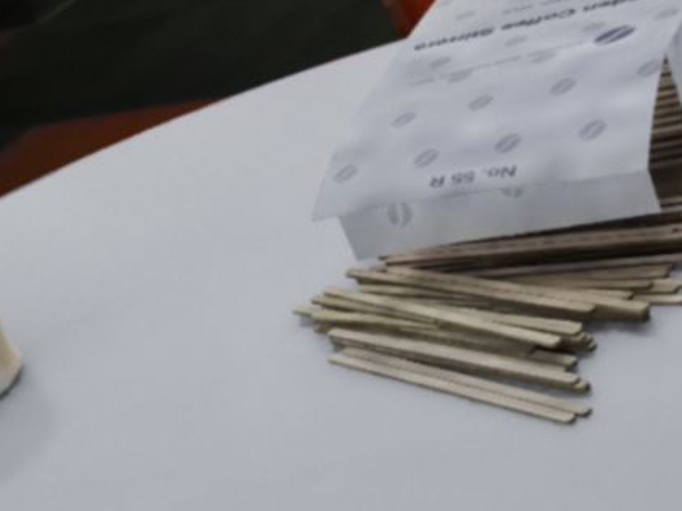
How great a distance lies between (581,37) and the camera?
0.776 m

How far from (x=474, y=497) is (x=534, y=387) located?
66 millimetres

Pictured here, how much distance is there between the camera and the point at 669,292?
693 mm

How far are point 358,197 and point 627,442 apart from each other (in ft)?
0.577

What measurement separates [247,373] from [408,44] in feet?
0.600

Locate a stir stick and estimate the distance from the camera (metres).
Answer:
[539, 411], 0.653 metres

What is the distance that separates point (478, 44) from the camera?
0.817 meters

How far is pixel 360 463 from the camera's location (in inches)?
26.42

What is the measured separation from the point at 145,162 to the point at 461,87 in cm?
33.0

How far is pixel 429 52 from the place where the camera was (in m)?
0.831

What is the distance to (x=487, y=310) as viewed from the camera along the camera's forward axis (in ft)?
2.407

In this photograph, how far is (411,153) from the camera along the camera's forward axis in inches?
29.46

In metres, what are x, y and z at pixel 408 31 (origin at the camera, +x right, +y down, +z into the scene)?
(0.059, -0.196, 1.601)

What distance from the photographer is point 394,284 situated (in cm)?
77.4

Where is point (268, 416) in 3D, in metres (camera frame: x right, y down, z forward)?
(-0.029, 0.064, 0.729)
